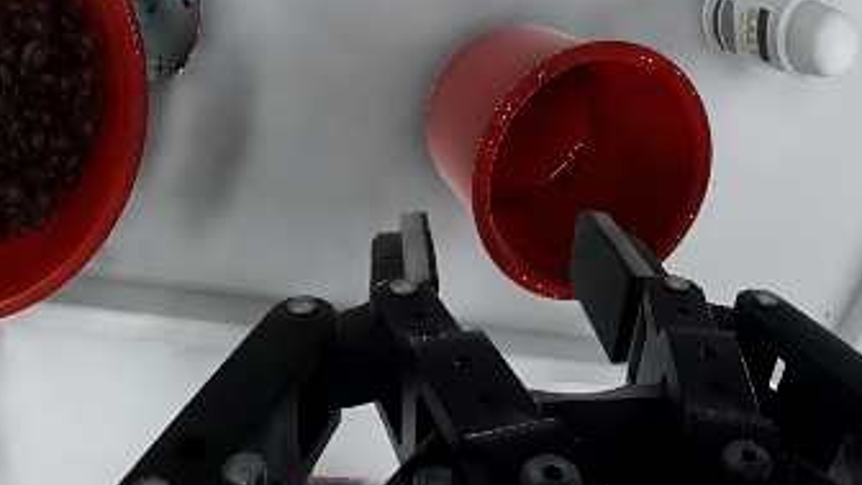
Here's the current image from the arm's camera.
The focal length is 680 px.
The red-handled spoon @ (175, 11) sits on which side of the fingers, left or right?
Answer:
left
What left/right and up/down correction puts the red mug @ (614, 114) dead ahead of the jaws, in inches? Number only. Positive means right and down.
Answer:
(2.8, -0.3)
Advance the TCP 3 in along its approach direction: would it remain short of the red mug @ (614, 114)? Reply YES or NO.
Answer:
YES.
